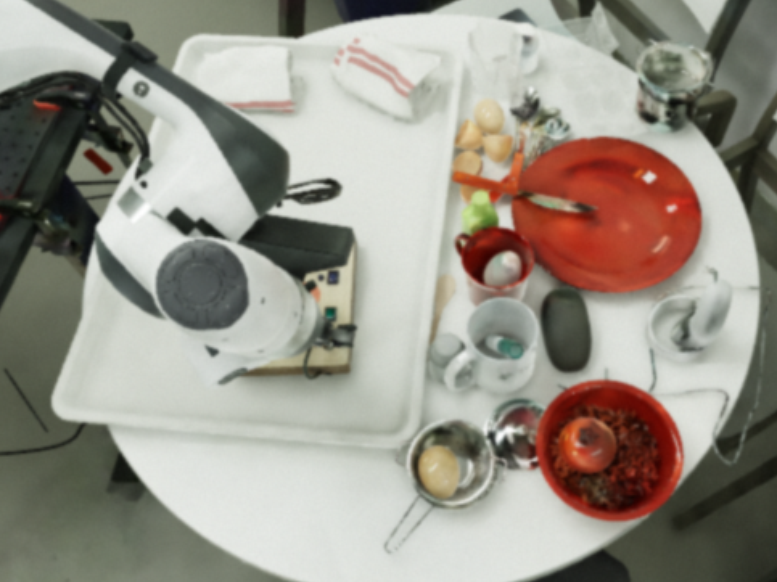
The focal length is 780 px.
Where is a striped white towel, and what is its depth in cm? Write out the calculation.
Location: (402, 73)
Edges: (341, 48), (434, 94)
Span in the image = √((434 - 341)² + (94 - 48)²) = 104 px
Real span ≈ 15.8 cm
Distance from the camera = focal length × real span / span in the image = 780 × 15.8 / 104 = 118.5 cm
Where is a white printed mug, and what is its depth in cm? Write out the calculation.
Location: (526, 333)
Edges: (486, 390), (500, 297)
Span in the image = √((500 - 486)² + (390 - 297)²) = 94 px
Real span ≈ 11.9 cm
Distance from the camera = focal length × real span / span in the image = 780 × 11.9 / 94 = 98.7 cm
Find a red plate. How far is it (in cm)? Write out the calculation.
Location: (637, 241)
Edges: (511, 214), (701, 214)
Span in the image = 701 - 511 = 190 px
Real span ≈ 25.6 cm
Distance from the camera = focal length × real span / span in the image = 780 × 25.6 / 190 = 105.1 cm
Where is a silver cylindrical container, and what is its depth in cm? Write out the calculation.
Location: (665, 76)
Edges: (637, 71), (712, 71)
Span in the image = 712 - 637 = 75 px
Real span ≈ 10.2 cm
Distance from the camera = focal length × real span / span in the image = 780 × 10.2 / 75 = 106.1 cm
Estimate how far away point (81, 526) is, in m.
1.620
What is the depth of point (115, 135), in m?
1.215
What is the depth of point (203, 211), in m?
0.638
